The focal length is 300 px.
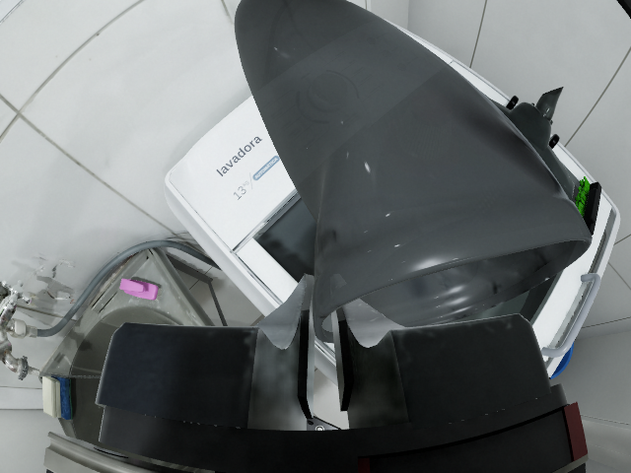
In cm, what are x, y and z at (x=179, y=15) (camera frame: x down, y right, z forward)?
(-30.2, -18.5, 30.0)

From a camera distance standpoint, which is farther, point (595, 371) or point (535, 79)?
point (595, 371)

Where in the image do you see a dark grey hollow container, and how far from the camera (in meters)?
(359, 86), 0.100 meters

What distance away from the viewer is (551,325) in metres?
0.327

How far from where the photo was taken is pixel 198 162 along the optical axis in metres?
0.401

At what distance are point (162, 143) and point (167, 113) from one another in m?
0.053

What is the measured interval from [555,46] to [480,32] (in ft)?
0.604

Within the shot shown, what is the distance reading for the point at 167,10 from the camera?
0.281 m

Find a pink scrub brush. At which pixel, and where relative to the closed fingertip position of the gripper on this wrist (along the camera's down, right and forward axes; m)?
(139,288), offset (0.075, -0.315, 0.321)

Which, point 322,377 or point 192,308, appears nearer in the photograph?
point 192,308

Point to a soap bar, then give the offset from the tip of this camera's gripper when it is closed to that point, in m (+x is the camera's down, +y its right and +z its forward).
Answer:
[53,395], offset (0.340, -0.589, 0.276)

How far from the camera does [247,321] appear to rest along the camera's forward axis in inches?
50.56

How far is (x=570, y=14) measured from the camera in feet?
0.978

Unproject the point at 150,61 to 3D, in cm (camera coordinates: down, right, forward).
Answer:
(-24.3, -22.9, 32.1)

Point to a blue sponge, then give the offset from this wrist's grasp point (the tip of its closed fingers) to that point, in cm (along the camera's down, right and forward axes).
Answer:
[65, 413], offset (38.1, -56.5, 27.8)

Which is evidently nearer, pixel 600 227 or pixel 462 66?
pixel 600 227

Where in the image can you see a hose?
(204,258)

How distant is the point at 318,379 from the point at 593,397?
1.116 metres

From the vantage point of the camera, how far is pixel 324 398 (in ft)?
3.851

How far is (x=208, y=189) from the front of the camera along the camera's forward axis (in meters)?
0.402

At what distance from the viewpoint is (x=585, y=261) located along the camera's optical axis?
0.347 m

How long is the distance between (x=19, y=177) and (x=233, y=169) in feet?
1.069
